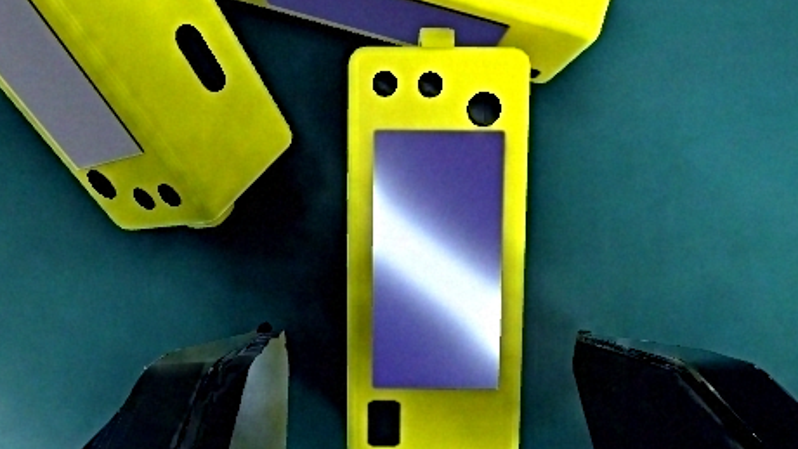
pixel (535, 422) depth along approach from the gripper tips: 1.2 centimetres
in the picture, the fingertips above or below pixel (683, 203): Below
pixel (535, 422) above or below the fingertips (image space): Below
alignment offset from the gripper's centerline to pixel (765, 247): Right by 6.2 centimetres / up by 0.7 centimetres
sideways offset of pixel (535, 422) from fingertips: Right by 2.2 centimetres
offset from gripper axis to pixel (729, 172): Right by 5.5 centimetres / up by 1.9 centimetres
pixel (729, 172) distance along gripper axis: 2.7 centimetres
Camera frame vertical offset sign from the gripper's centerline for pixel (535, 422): Down
